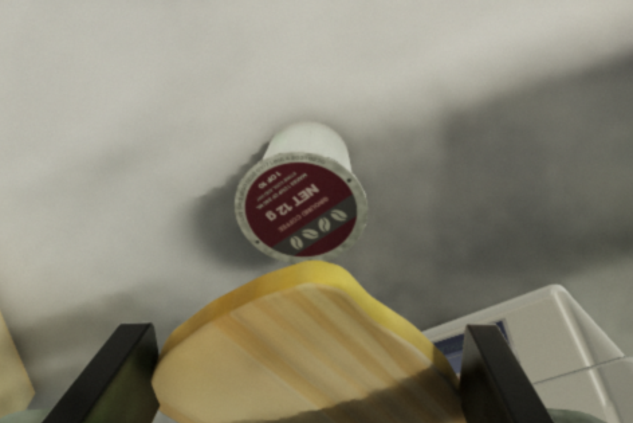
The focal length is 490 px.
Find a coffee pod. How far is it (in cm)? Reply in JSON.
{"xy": [323, 198], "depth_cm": 17.9}
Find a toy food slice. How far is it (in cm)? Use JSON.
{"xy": [242, 365], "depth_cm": 10.5}
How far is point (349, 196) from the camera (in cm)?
17.9
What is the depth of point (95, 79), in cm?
20.0
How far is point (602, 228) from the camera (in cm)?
24.2
